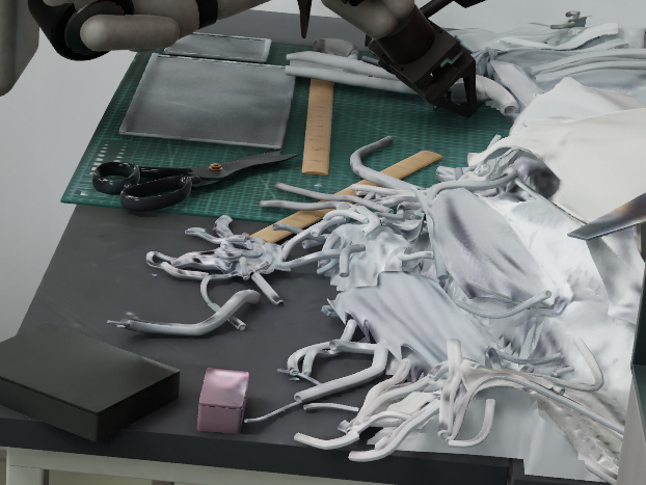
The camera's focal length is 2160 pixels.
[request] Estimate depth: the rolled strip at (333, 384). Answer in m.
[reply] 1.70 m
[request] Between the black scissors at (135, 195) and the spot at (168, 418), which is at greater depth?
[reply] The black scissors at (135, 195)
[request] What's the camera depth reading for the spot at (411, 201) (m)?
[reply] 2.08 m
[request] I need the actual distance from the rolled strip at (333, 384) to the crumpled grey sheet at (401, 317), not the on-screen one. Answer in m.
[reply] 0.11 m
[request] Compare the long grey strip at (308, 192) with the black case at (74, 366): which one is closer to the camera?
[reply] The black case
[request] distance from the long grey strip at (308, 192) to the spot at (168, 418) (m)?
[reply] 0.50 m
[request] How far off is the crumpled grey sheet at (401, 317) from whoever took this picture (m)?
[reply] 1.79 m
